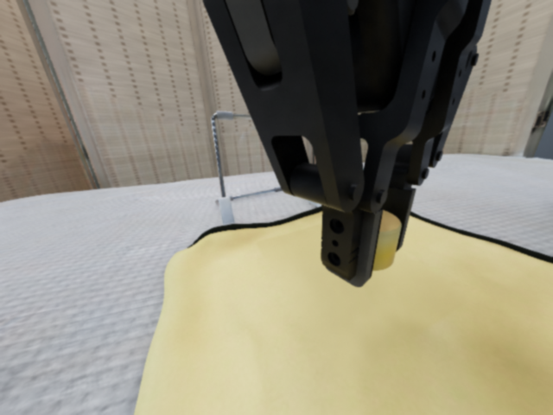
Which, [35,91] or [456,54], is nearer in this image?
[456,54]

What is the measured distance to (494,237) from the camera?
0.623 ft

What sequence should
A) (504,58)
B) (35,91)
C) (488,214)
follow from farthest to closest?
1. (35,91)
2. (504,58)
3. (488,214)

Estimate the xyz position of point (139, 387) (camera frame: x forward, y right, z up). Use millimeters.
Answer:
(92, -67, -88)

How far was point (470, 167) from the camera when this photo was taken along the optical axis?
0.48 m

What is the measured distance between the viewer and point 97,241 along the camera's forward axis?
0.776 feet

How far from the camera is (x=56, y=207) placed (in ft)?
1.24

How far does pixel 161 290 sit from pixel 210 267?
0.04m

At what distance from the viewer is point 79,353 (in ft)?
0.36

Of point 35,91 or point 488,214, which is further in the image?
point 35,91

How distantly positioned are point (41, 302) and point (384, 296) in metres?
0.26

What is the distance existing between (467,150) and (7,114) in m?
1.57

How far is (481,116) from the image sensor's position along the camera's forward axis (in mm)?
637

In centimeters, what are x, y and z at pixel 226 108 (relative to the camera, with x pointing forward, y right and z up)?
(84.9, -22.4, 44.7)

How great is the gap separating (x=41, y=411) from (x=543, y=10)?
1.10 meters

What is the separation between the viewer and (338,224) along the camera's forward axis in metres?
0.08

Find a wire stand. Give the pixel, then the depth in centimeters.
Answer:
[223,203], 22.0 centimeters

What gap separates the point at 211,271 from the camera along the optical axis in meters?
0.16
